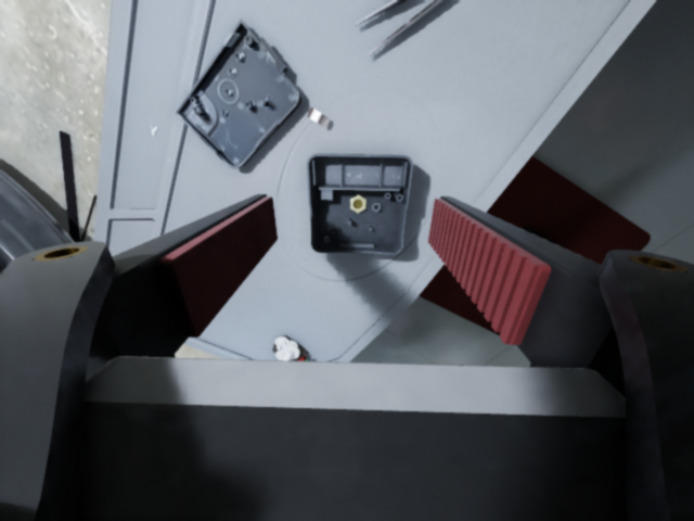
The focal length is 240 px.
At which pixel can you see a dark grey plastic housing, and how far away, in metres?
(358, 210), 0.149 metres

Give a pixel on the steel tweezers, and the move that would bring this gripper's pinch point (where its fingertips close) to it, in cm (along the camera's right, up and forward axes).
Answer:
(397, 33), offset (2.1, 8.4, -0.9)

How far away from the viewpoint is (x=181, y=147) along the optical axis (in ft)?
0.47

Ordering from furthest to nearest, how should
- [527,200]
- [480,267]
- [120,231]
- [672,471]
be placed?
[527,200], [120,231], [480,267], [672,471]

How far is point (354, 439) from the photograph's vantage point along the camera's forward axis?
0.062 feet

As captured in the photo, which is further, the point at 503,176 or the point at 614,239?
the point at 614,239

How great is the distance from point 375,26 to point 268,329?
205 millimetres

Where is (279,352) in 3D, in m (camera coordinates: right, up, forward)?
(-0.057, -0.077, 0.204)

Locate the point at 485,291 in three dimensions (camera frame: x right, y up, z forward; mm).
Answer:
(38, -9, 68)

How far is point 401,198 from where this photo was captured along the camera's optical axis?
0.14 metres

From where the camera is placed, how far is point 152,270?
4.9cm

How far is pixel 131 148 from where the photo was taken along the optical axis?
0.14 metres

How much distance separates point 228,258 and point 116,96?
14.0cm

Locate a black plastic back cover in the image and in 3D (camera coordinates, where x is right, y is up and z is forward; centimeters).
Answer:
(257, 104), at (-4.8, 8.4, 13.1)

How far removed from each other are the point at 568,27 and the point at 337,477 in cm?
19.1

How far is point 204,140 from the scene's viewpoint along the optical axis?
0.446 ft

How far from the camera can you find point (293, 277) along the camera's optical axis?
0.18 metres

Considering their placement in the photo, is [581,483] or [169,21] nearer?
[581,483]

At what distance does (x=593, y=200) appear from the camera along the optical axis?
63.2cm

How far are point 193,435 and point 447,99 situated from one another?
162 millimetres
